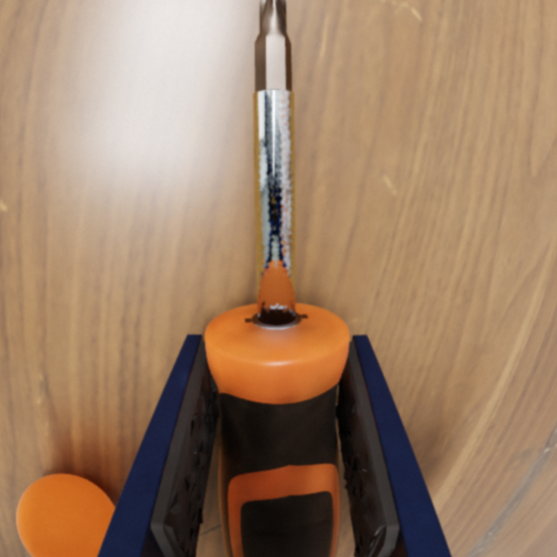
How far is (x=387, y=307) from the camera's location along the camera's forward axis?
0.128 m

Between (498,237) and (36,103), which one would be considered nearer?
(36,103)

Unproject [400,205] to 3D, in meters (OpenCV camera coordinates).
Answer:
(0.039, -0.023, 0.118)

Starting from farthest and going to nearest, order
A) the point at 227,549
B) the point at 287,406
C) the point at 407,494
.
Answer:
the point at 227,549 → the point at 287,406 → the point at 407,494

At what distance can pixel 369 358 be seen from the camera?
0.084 m

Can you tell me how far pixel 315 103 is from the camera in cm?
10.4

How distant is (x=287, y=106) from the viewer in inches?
2.74

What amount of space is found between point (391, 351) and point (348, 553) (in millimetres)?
133

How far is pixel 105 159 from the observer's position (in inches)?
3.88

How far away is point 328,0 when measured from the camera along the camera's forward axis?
0.094 meters

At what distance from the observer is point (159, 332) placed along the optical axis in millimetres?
117

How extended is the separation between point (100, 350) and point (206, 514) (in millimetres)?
90

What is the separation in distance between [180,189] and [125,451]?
99 mm

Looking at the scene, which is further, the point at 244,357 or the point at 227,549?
the point at 227,549

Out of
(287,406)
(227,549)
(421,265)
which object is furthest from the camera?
(421,265)

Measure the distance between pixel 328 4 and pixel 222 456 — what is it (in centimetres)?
13.0

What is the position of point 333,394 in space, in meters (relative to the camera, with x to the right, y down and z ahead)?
(0.012, 0.026, 0.081)

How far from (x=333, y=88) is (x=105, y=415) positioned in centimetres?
13.3

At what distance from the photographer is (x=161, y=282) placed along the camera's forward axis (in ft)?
0.368

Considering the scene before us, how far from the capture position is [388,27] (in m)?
0.099

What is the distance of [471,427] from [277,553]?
4.61 inches

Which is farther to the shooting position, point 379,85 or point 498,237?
point 498,237

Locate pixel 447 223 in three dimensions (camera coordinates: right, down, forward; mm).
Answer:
(58, -18, 122)
